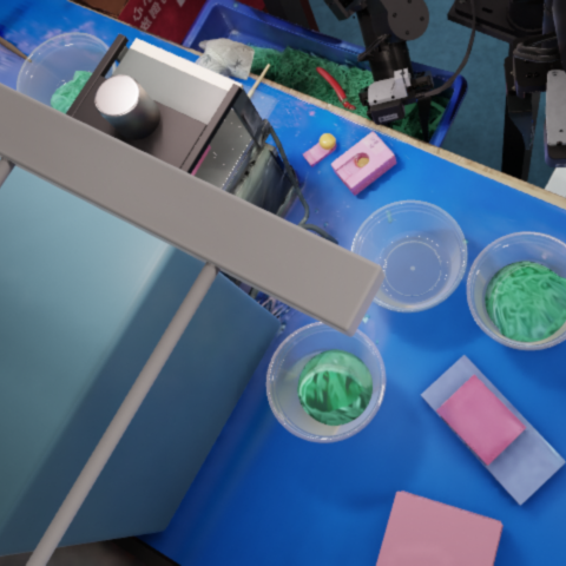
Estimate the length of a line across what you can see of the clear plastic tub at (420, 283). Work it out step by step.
Actual span ≈ 13.7 cm
Edge pixels: (391, 204), (434, 306)
Span in pixels = sqrt((434 - 391)^2 + (306 - 204)^2) = 111 px
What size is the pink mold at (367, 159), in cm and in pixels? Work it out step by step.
Actual span ≈ 7.2 cm
Edge pixels: (341, 180), (386, 145)
Span in pixels = sqrt((386 - 341)^2 + (180 - 145)^2) = 57 px
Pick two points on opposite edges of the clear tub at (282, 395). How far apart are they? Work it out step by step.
Actual span ≈ 13.5 cm
Edge pixels: (267, 372), (384, 395)
Span in pixels = sqrt((384 - 267)^2 + (395 - 372)^2) = 119 px
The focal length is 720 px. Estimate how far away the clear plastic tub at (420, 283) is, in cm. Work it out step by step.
Distance from the camera = focal length * actual span / span in pixels = 720 * 13.7 / 111 = 88.9 cm
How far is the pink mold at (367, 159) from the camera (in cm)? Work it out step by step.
Distance from the camera = focal length * actual span / span in pixels = 720 * 7.2 / 57 = 90.9 cm
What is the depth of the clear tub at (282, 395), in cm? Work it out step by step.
Distance from the camera = focal length * actual span / span in pixels = 720 * 13.5 / 119 = 81.7 cm
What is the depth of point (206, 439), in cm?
83.5
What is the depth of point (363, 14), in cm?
95.6
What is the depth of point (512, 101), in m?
0.634
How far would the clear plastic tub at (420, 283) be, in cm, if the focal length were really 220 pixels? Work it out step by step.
Distance from the camera = focal length * actual span / span in pixels = 220 * 13.7 / 111 = 27.2 cm
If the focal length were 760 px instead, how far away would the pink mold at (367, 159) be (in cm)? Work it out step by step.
Distance from the camera = focal length * actual span / span in pixels = 760 * 7.2 / 57 = 96.0 cm
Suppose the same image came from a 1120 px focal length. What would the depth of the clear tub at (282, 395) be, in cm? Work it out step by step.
Distance from the camera = focal length * actual span / span in pixels = 1120 * 13.5 / 119 = 127.1 cm
